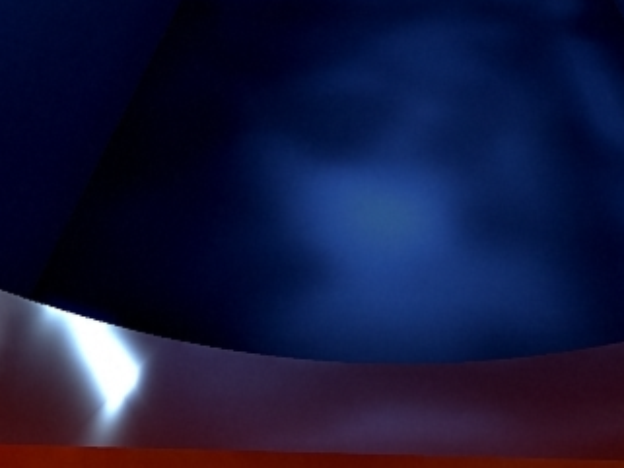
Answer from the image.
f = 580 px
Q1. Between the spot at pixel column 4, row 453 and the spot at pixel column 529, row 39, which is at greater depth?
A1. the spot at pixel column 4, row 453

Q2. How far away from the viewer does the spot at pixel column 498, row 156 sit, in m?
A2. ~0.035m

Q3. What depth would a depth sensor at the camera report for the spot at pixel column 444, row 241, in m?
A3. ~0.031m

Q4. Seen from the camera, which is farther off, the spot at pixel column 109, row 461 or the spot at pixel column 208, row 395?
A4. the spot at pixel column 109, row 461

